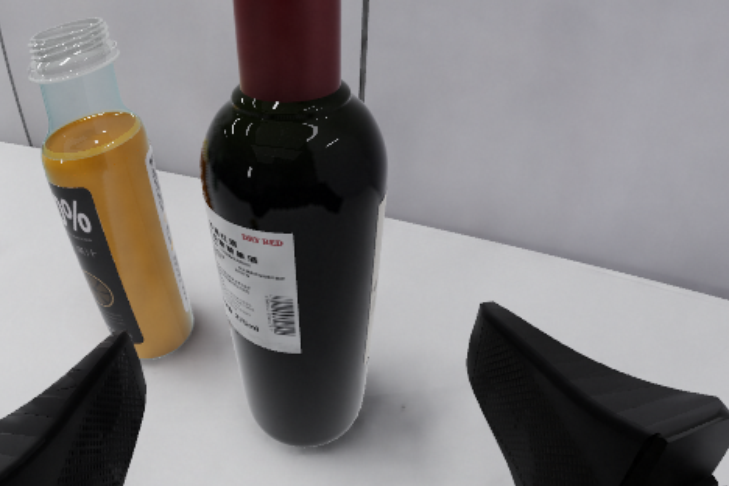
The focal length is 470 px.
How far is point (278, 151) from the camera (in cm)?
12.3
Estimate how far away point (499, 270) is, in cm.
31.7
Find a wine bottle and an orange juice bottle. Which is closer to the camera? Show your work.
Wine bottle: at (279, 229), depth ≈ 13.1 cm
Orange juice bottle: at (94, 186), depth ≈ 18.8 cm
Comparison: 13.1 < 18.8
Answer: wine bottle
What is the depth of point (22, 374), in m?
0.25
